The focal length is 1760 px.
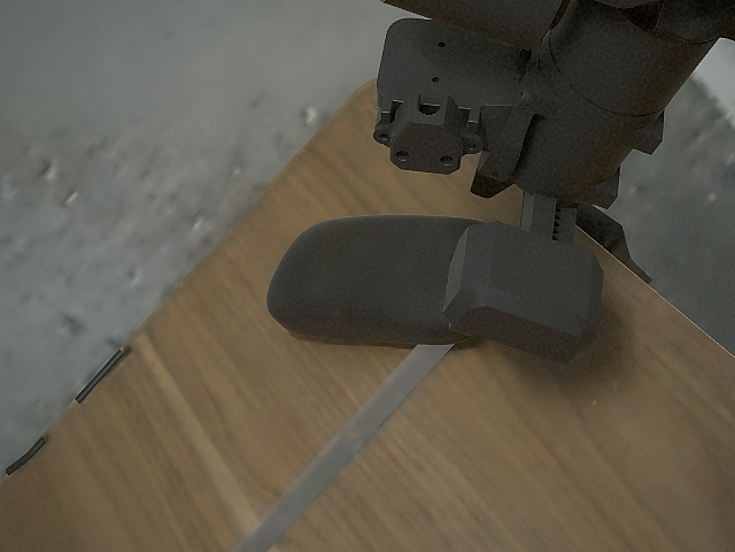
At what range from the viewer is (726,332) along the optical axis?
1.255 meters

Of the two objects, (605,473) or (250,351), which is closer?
(605,473)

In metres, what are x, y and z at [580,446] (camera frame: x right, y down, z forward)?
(0.093, 0.075, 0.770)

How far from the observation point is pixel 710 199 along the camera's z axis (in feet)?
3.926

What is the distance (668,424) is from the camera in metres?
0.743

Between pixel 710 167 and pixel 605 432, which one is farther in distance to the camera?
pixel 710 167

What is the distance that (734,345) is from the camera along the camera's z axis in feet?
4.146

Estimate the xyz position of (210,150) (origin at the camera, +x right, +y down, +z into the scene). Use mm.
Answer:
(-92, -74, 1034)

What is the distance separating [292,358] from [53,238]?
17.3 cm

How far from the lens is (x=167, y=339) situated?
1.035 meters

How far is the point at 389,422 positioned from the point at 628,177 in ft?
1.203

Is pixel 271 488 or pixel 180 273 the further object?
pixel 180 273

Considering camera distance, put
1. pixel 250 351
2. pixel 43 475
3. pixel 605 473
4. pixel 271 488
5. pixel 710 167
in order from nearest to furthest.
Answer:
pixel 605 473 < pixel 271 488 < pixel 250 351 < pixel 43 475 < pixel 710 167

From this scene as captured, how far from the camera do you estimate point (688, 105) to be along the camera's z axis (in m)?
1.155

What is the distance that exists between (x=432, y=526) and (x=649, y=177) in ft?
1.434

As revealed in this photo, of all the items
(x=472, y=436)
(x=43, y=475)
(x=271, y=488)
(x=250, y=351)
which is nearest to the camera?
(x=472, y=436)

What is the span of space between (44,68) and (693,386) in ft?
1.382

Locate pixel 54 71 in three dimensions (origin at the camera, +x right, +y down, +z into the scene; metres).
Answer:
(-0.173, -0.113, 0.976)

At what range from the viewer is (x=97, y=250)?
1.034 metres

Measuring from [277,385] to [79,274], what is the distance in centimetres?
16.6

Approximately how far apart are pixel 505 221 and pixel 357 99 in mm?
190

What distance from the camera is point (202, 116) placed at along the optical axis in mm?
1023

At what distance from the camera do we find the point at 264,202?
1.050 metres
